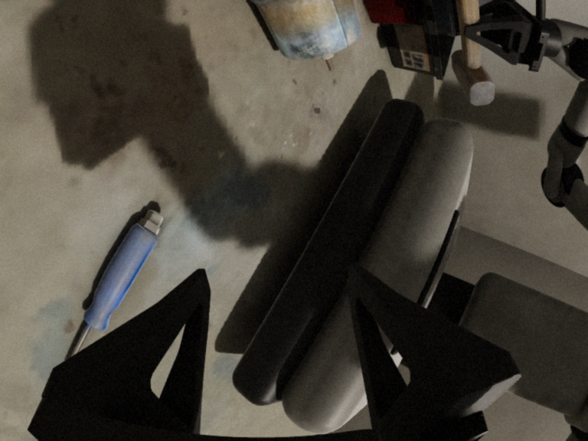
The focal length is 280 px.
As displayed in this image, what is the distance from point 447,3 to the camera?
38.7cm

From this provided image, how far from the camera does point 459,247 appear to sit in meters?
1.437

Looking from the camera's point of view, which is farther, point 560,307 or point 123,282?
point 560,307

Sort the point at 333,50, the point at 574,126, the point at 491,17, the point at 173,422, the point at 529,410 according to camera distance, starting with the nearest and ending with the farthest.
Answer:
1. the point at 173,422
2. the point at 333,50
3. the point at 574,126
4. the point at 491,17
5. the point at 529,410

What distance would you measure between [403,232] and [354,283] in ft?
0.729

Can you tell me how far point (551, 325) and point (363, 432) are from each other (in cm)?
47.9

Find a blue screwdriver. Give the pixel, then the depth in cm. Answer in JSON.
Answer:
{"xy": [123, 274], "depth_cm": 19.3}

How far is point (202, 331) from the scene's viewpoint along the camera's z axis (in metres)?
0.101

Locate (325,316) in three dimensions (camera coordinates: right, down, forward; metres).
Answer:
(0.038, 0.114, 0.319)

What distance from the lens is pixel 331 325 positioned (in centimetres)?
30.3

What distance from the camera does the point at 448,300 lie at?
0.483 metres

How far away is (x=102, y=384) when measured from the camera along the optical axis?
4.1cm

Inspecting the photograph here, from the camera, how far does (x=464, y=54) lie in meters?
0.280

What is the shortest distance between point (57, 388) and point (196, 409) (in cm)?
5.9

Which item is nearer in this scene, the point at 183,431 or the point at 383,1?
the point at 183,431

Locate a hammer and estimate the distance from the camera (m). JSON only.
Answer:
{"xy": [481, 93], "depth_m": 0.288}

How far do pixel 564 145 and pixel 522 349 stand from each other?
1.171 ft

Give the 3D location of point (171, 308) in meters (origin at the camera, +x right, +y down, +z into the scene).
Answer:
(-0.036, 0.026, 0.076)

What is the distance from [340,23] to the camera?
200 mm
